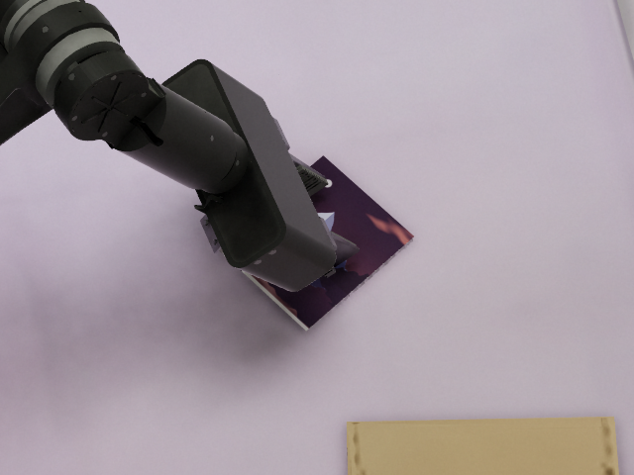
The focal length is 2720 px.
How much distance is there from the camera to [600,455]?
1800 millimetres

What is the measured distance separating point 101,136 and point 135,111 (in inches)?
0.99

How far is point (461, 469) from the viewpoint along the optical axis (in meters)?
1.795

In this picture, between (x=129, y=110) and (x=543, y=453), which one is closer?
(x=129, y=110)

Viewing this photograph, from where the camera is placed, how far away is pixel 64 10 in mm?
1616

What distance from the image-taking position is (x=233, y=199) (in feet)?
5.665

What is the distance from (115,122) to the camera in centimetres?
162.8

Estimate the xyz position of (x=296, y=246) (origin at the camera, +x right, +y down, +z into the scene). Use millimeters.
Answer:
(-13, 6, 1718)

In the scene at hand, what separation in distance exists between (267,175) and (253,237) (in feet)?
0.142

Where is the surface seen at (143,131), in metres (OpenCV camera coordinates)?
(-0.105, -0.064, 1.647)

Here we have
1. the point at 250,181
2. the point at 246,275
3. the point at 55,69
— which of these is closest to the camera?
the point at 55,69

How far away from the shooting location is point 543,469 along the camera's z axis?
179.5 centimetres

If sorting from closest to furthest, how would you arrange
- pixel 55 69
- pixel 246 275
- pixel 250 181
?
pixel 55 69 → pixel 250 181 → pixel 246 275

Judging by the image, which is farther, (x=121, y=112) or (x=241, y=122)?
(x=241, y=122)

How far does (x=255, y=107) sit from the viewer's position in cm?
179.2

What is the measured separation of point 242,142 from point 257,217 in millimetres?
50

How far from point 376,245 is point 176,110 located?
272mm

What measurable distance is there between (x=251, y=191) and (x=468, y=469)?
0.242 meters

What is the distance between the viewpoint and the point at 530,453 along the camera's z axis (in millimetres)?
1800

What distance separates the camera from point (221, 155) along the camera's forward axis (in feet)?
5.562

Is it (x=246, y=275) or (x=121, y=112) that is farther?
(x=246, y=275)

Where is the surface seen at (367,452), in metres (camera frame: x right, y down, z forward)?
(0.033, 0.142, 1.800)

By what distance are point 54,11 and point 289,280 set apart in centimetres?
25.3
